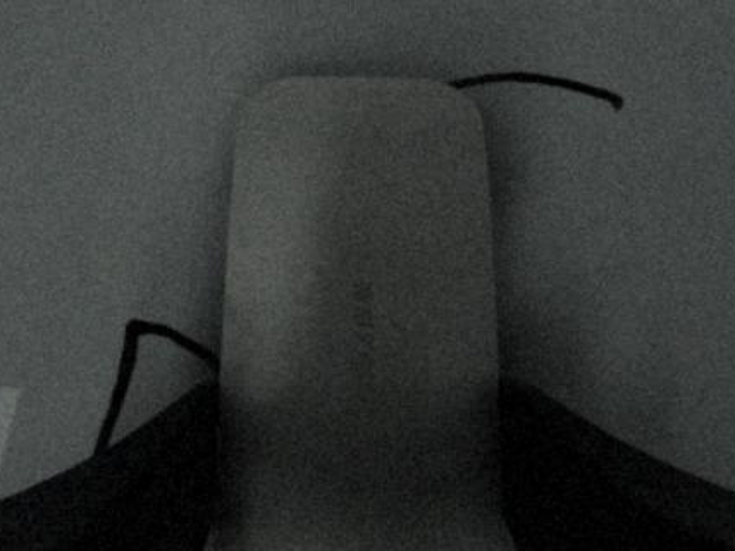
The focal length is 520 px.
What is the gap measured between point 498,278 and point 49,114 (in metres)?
0.138

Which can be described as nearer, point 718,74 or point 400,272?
point 400,272

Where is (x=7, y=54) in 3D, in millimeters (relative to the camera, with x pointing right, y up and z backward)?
(-108, 66, -152)

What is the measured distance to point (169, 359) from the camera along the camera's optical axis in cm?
13.8

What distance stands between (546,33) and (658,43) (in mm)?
34

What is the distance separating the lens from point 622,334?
145 mm

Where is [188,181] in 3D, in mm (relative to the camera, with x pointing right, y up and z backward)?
(-51, 27, -147)

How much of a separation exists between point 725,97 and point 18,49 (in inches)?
8.39

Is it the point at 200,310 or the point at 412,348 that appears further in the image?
the point at 200,310

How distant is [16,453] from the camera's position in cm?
13.1

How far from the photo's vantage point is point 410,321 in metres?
0.111

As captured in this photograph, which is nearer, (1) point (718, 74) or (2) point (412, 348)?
(2) point (412, 348)

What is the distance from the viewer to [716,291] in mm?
149

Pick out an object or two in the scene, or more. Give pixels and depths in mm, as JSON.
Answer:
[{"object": "white eraser", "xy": [329, 198], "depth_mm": 117}]

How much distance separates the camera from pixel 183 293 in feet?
0.463

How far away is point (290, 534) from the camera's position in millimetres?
105

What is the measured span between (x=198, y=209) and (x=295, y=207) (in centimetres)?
4.4

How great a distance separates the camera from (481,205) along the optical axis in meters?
0.120
